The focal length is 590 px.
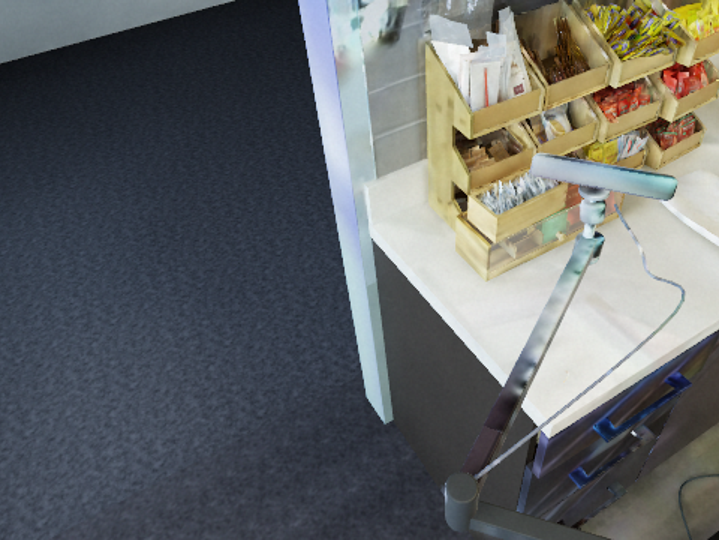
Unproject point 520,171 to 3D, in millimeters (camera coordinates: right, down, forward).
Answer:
(319, -194, 1141)

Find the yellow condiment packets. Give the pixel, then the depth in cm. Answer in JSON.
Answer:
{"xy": [638, 21], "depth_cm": 114.6}

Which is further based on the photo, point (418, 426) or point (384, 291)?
point (418, 426)

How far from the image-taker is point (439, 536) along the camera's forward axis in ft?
5.439

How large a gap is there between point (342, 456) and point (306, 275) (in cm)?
84.2

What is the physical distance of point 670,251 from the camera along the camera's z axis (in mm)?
1163

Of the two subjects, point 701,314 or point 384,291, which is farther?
point 384,291

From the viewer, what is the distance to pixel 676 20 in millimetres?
1117

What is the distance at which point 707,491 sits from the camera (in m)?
1.653

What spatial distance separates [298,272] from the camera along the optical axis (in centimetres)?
247.8

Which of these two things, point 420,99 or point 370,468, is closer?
point 420,99

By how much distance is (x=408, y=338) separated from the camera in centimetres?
142.0

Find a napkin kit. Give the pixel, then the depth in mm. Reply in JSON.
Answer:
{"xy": [484, 83], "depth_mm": 1005}

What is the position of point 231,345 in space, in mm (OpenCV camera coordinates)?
(-480, 285, 2237)

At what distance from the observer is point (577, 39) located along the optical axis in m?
1.158

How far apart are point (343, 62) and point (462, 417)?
791mm

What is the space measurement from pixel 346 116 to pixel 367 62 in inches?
4.26

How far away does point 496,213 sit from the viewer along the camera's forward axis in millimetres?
1071

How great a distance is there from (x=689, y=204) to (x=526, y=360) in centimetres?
84.3
